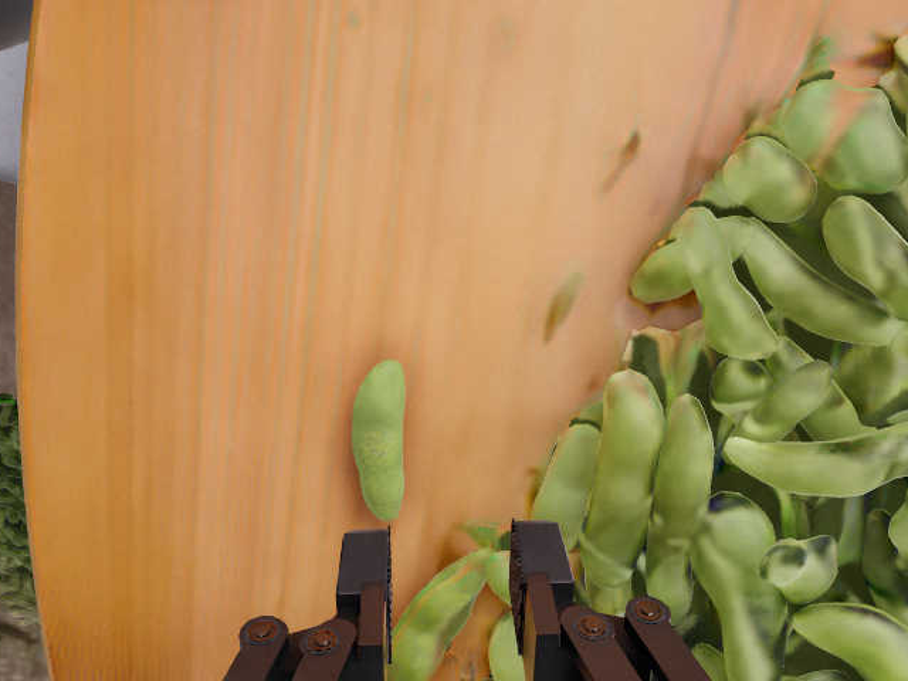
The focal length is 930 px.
Do you know how far the fingertips are from the green edamame pod at [366, 422]? -> 3.9 cm
what correction lines the end effector up with the spot at [823, 409]? horizontal and vertical -> Right by 8.0 cm / up by 1.4 cm
Give the along-axis distance from the fingertip plane to the spot at [819, 565]. -> 0.5 cm
What's the sideways correction so the jaws line up with the spot at [768, 351]? -> Right by 6.8 cm
With a tolerance of 5 cm, is the gripper pointed at the spot at [819, 565]? -> Nope
Looking at the wrist feed, should the fingers be moved up or down to point at the spot at [768, 351]? -> Up
How deep is the spot at [768, 351] relative to the fingertips, in the gripper's pointing direction? -> 2.6 cm
